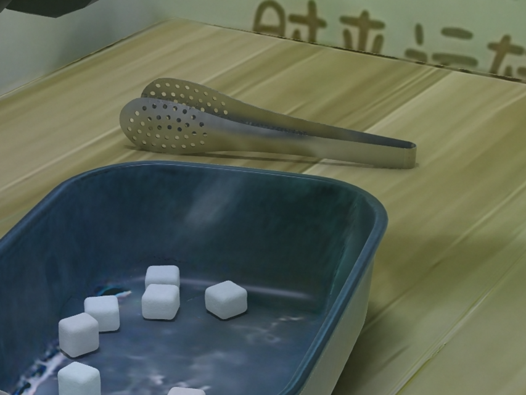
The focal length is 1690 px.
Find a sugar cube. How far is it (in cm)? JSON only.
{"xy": [235, 299], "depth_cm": 81.9}
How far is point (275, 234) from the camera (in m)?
0.841
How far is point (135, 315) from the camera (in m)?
0.826
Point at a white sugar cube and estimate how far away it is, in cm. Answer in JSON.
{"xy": [83, 334], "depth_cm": 78.4}
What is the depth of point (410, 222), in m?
0.933
